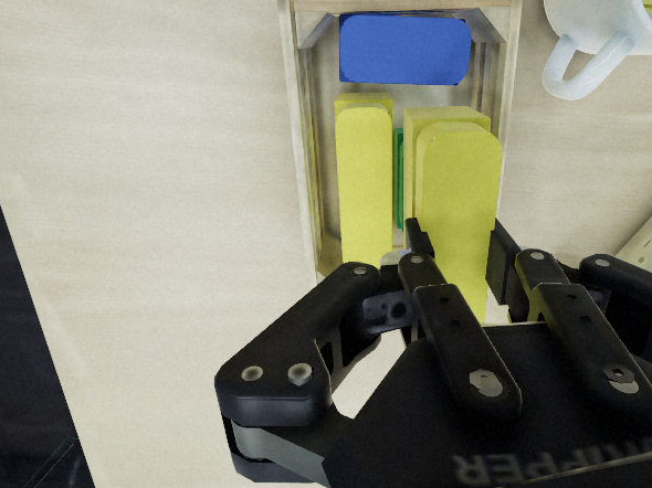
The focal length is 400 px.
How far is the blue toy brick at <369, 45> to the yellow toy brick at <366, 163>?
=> about 2.2 in
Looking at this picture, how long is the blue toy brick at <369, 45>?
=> about 2.4 in
